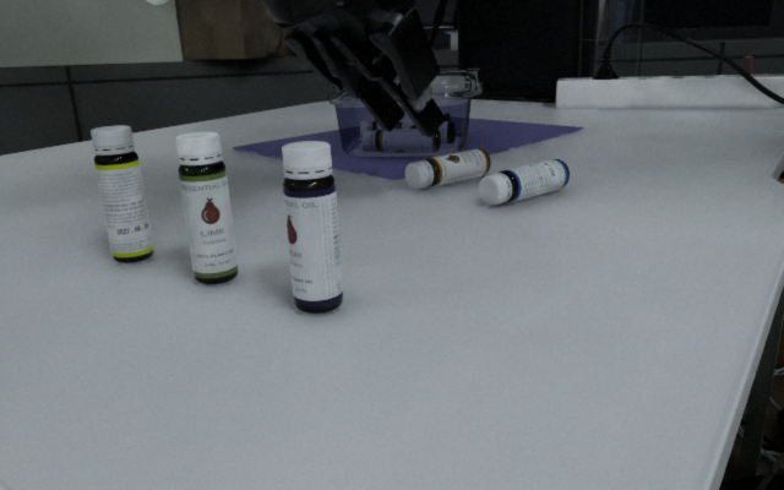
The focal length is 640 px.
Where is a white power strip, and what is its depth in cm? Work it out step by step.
Location: (678, 90)
Opposite edges: (669, 75), (669, 107)
Span in pixels = 107 − 75 = 32 px
Actual span ≈ 4.4 cm
Distance = focal length × actual span ÷ span in pixels = 640 × 4.4 ÷ 32 = 88.0 cm
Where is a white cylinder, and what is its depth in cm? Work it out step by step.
Location: (205, 245)
Opposite edges: (201, 165), (216, 284)
Span in pixels = √((216 − 201)² + (284 − 165)²) = 120 px
Actual span ≈ 6.3 cm
Distance = focal length × actual span ÷ span in pixels = 640 × 6.3 ÷ 120 = 33.6 cm
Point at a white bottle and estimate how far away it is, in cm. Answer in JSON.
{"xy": [446, 170], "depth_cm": 51.9}
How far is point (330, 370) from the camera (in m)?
0.250
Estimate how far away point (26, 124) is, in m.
2.053
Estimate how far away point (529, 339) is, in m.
0.268
